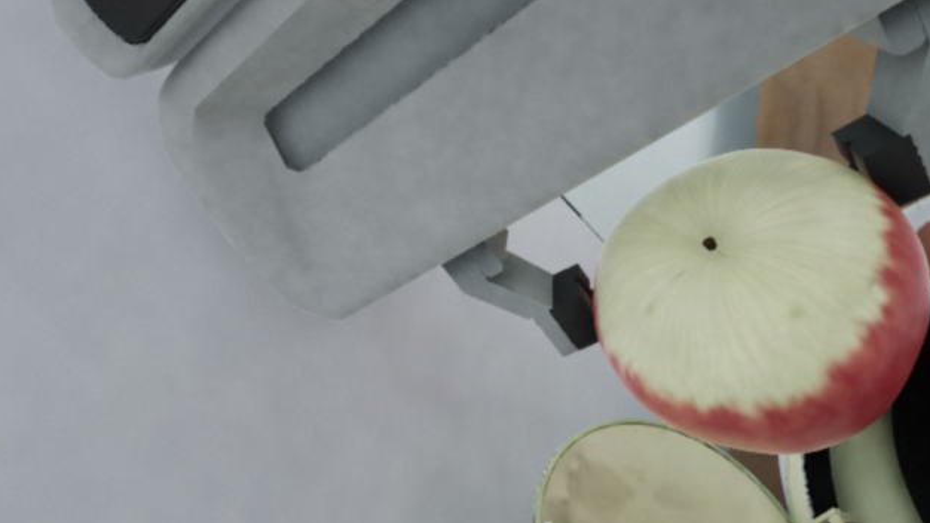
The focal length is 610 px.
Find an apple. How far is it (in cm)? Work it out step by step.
Pixel: (752, 241)
Edges: (725, 445), (798, 151)
Size in pixels = √((798 − 725)² + (445 − 151)²) = 303 px
Real size ≈ 6.8 cm
Distance = focal length × real size / size in pixels = 610 × 6.8 / 303 = 13.7 cm
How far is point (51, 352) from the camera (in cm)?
16.9
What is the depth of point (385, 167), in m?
0.14
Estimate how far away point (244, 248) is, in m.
0.16
